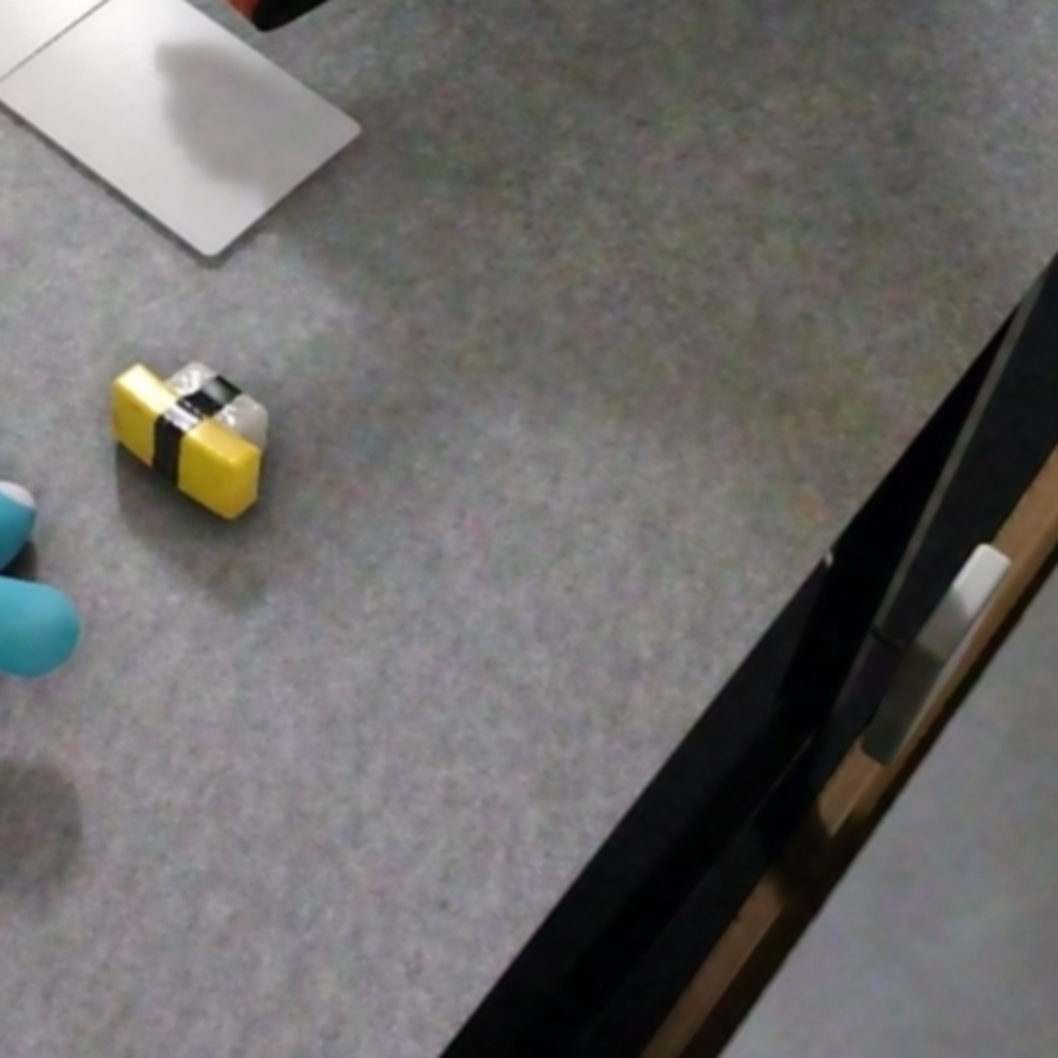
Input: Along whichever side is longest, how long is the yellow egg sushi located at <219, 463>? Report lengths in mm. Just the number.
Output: 43
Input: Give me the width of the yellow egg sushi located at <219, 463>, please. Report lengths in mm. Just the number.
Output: 28
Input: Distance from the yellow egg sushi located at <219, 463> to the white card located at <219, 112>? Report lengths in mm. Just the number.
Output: 127
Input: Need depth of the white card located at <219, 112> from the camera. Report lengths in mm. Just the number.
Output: 613
